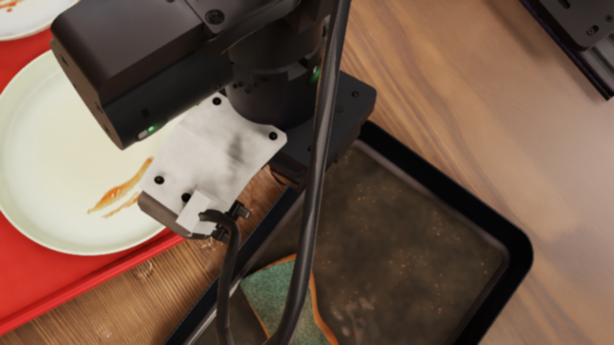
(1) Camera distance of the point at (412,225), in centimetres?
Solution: Around 57.4 cm
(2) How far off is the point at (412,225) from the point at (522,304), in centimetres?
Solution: Around 10.8 cm
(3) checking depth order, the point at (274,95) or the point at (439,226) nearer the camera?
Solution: The point at (274,95)
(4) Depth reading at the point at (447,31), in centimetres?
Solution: Around 62.0 cm
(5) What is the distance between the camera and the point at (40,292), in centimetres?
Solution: Around 57.1 cm
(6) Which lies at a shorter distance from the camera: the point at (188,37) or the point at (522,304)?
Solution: The point at (188,37)
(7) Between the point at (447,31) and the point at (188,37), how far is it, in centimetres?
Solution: Around 38.2 cm
